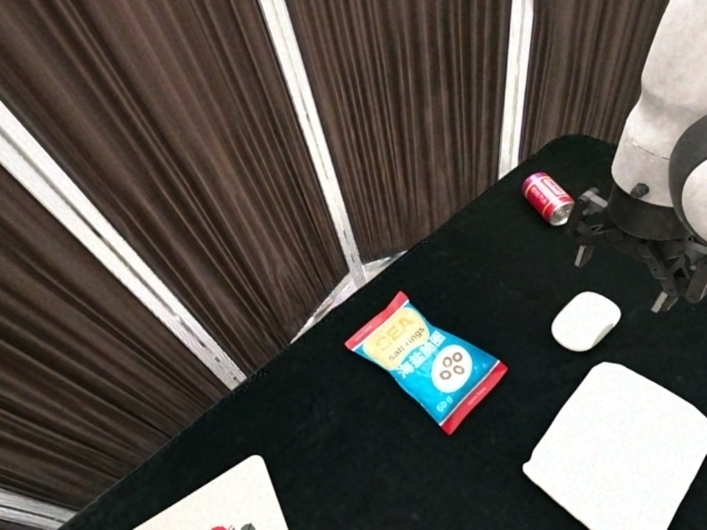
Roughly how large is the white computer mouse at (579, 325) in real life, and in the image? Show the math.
True size ≈ 9.5 cm
Endpoints: (561, 344), (607, 298)
Size in pixels = √((607 − 561)² + (344 − 298)²) = 65 px
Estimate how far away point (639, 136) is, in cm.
33.1
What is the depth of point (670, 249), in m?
0.398
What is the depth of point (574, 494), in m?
0.450
